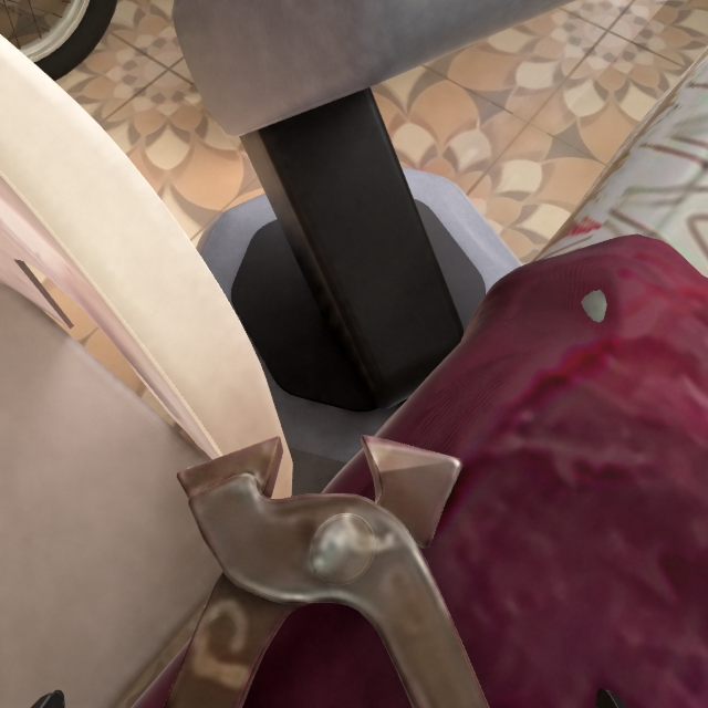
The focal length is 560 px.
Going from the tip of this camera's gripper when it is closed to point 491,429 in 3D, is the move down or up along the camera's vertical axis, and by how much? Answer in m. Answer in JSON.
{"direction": "up", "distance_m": 0.033}

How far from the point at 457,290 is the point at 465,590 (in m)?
0.644

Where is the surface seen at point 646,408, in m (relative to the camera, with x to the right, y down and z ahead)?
(0.076, 0.014, 0.144)

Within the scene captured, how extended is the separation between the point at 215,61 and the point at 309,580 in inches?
19.61

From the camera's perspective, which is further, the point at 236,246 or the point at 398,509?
the point at 236,246

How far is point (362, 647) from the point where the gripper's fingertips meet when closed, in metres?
0.032

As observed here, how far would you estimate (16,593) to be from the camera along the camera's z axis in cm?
46.8

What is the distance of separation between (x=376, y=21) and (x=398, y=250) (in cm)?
38.9

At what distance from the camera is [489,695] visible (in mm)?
119

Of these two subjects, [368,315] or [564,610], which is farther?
[368,315]

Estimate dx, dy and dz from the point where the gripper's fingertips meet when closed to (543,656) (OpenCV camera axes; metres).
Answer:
(0.045, 0.013, 0.028)

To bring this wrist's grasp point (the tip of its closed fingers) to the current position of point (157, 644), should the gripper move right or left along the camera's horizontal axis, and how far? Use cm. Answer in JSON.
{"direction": "left", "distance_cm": 15.7}

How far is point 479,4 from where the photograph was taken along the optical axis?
0.238 metres

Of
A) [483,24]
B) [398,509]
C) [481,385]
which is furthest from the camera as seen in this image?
[483,24]

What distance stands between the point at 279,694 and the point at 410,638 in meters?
0.037

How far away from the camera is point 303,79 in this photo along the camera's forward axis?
31.4 cm

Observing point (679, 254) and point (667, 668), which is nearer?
point (667, 668)

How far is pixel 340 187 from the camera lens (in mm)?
579

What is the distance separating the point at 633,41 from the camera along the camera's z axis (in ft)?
4.478

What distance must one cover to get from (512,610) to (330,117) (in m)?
0.534

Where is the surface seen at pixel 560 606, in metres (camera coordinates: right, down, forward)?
(0.046, 0.057, 0.125)

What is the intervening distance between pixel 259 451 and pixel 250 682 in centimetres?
4.6

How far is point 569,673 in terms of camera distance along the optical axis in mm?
120

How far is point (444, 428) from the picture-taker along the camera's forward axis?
155mm

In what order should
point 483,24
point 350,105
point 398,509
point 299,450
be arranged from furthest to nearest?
point 299,450 → point 350,105 → point 483,24 → point 398,509

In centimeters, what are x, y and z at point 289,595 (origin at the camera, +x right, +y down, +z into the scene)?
(-1.2, 4.6, 10.7)

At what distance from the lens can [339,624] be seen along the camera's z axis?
0.409 ft
